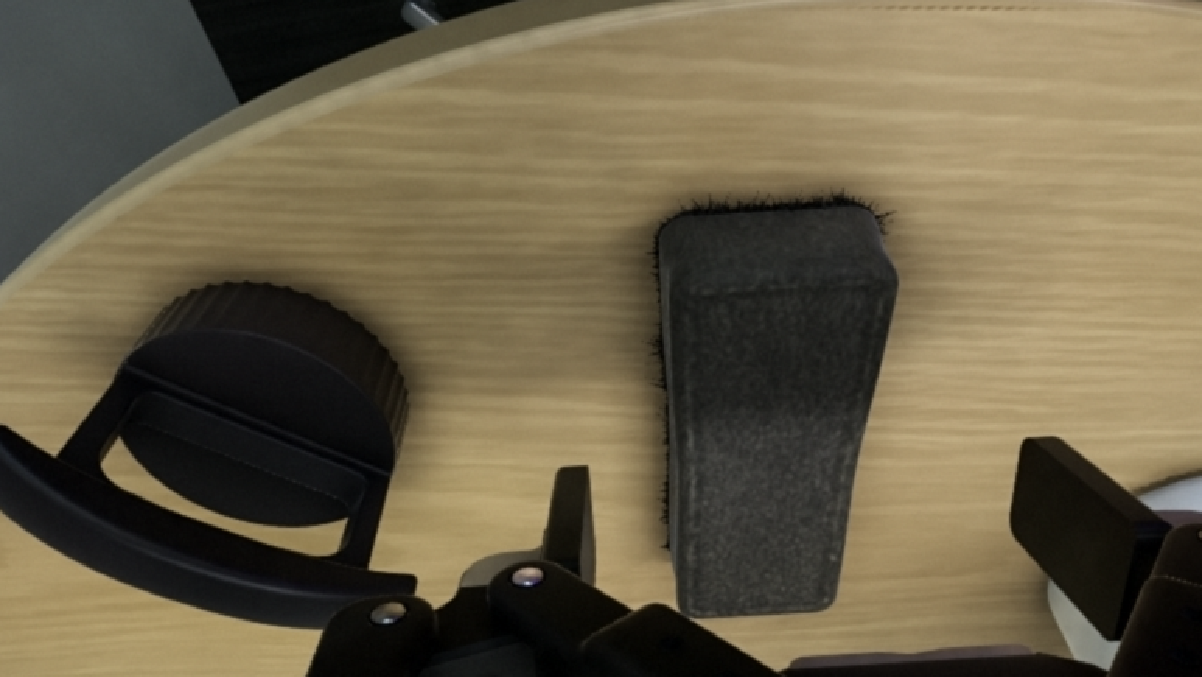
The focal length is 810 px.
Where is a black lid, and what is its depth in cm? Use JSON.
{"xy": [196, 394], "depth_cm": 19.3}
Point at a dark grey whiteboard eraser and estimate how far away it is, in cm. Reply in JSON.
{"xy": [764, 280], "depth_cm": 16.9}
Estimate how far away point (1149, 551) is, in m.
0.122
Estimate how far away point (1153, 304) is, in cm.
21.2
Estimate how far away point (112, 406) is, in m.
0.180
